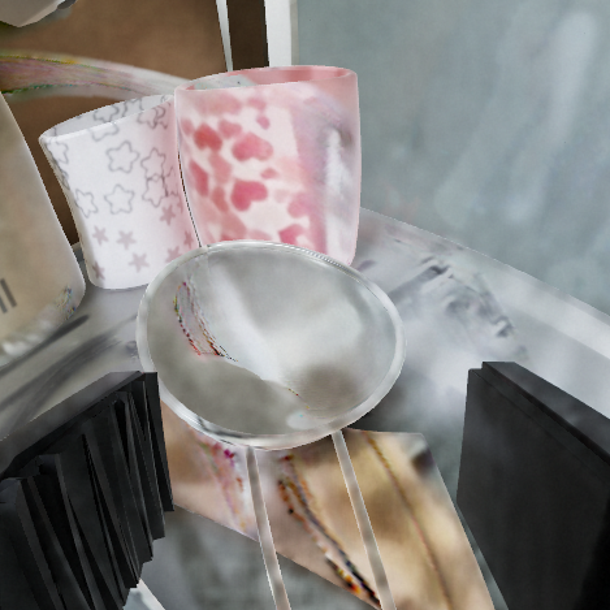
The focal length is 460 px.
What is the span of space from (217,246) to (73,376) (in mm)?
79

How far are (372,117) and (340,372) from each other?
24.7cm

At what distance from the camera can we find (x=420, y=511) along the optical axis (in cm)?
10.7

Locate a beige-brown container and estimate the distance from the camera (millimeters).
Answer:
(13, 255), 169 millimeters

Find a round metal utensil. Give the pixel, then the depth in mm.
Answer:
(262, 323), 161 mm

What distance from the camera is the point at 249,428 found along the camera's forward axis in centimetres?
13.0

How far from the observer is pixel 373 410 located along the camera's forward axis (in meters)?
0.142

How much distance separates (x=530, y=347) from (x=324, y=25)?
0.938ft

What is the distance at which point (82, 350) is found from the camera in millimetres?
179

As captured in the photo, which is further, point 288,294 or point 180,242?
point 180,242

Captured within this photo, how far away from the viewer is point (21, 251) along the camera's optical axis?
0.173m

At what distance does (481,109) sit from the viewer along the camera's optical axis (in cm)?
26.2

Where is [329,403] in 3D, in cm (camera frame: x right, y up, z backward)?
(0.8, -3.0, -13.8)

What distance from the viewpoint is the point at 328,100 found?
16.5cm

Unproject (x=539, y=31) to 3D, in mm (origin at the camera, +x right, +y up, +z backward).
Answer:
(124, 163, -210)

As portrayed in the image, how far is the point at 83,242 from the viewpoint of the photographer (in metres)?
0.211

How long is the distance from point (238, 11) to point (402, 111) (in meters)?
0.129

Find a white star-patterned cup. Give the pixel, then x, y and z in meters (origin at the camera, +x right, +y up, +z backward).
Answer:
(125, 211), at (-0.080, 0.045, -0.198)

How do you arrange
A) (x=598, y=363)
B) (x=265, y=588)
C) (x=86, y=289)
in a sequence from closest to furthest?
1. (x=265, y=588)
2. (x=598, y=363)
3. (x=86, y=289)

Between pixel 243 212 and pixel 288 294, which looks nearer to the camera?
pixel 288 294
